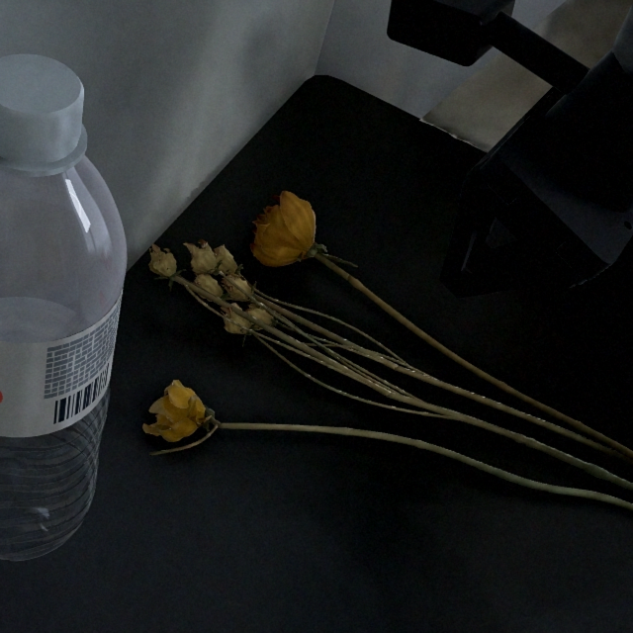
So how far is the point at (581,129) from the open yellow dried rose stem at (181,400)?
20.9cm
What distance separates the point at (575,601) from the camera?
46.8cm
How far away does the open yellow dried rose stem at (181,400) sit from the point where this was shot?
46.3cm
